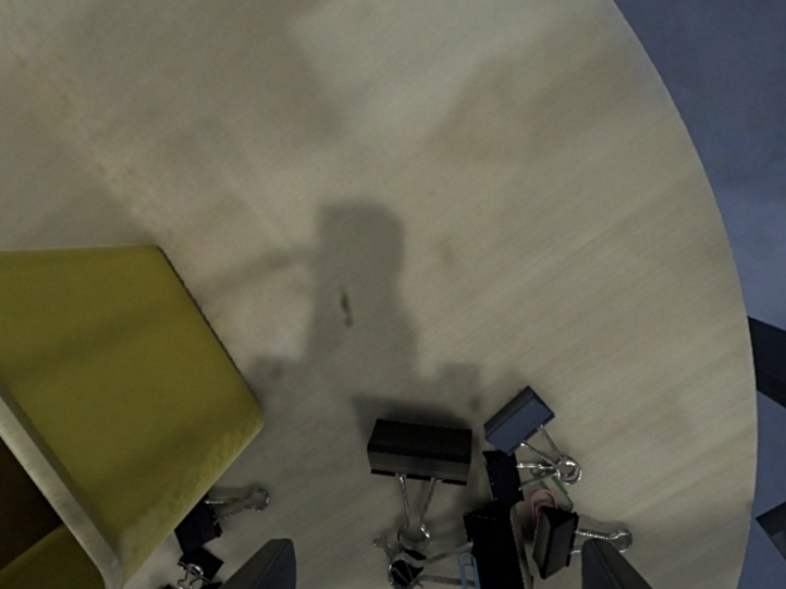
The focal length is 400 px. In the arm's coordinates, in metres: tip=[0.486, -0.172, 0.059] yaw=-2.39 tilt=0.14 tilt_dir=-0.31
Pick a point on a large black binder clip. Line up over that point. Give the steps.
Large black binder clip: pixel (417, 442)
Going straight down, the gripper lands at: (459, 358)
Error right in the image ≈ -0.019 m
Error up in the image ≈ -0.040 m
Image right, in the arm's axes = (cos(yaw), sin(yaw)) = (cos(-2.39), sin(-2.39)) = (-0.731, -0.683)
Image up, in the arm's axes = (-sin(yaw), cos(yaw)) = (0.683, -0.731)
Move = error right × image right + error up × image up = -0.019 × (-0.731, -0.683) + (-0.040) × (0.683, -0.731) = (-0.013, 0.042) m
Target = tip + move = (0.486, -0.172) + (-0.013, 0.042) = (0.473, -0.130) m
Distance to move = √((-0.013)² + 0.042²) = 0.044 m
Lined up to begin with (within 0.02 m)? 0.044 ≥ 0.02, so no
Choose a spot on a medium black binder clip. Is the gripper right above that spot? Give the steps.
Medium black binder clip: pixel (512, 490)
Going straight down, the gripper lands at: (459, 358)
Error right in the image ≈ 0.030 m
Error up in the image ≈ -0.068 m
Image right, in the arm's axes = (cos(yaw), sin(yaw)) = (cos(-2.39), sin(-2.39)) = (-0.731, -0.683)
Image up, in the arm's axes = (-sin(yaw), cos(yaw)) = (0.683, -0.731)
Move = error right × image right + error up × image up = 0.030 × (-0.731, -0.683) + (-0.068) × (0.683, -0.731) = (-0.068, 0.029) m
Target = tip + move = (0.486, -0.172) + (-0.068, 0.029) = (0.418, -0.143) m
Distance to move = √((-0.068)² + 0.029²) = 0.074 m
Lined up (within 0.02 m)? 0.074 ≥ 0.02, so no
